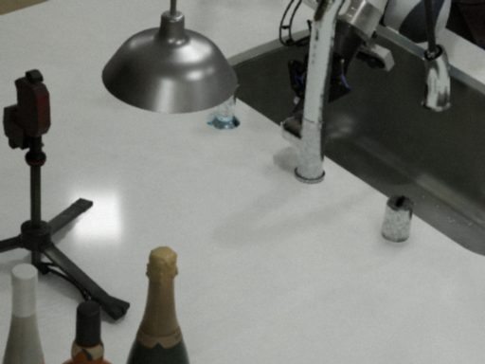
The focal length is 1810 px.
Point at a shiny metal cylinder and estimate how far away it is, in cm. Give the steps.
Pixel: (400, 207)
Edges: (394, 242), (400, 195)
Size in pixels = √((400 − 394)² + (242 − 195)²) = 47 px
Actual size ≈ 7.4 cm
Distance = focal length × actual size ÷ size in pixels = 1810 × 7.4 ÷ 47 = 285.0 cm
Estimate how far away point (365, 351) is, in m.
2.603
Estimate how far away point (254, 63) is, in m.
3.317
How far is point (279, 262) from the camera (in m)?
2.760
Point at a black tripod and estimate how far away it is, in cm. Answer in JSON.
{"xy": [34, 114], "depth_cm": 251.8}
